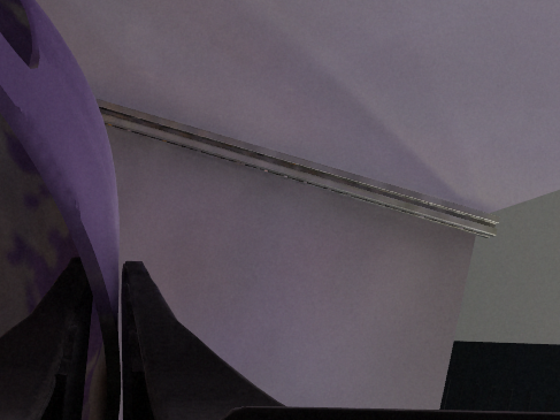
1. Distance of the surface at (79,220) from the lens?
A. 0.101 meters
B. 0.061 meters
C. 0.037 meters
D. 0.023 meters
A
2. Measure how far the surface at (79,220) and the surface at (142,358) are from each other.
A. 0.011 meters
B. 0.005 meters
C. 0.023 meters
C
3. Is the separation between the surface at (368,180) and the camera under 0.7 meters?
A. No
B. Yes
A
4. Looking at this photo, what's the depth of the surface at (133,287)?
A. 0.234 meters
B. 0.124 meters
B
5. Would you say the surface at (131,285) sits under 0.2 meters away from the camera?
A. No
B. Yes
B
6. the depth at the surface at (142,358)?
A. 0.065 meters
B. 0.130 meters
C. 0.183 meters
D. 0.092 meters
D
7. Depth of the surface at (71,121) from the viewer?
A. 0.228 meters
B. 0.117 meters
B
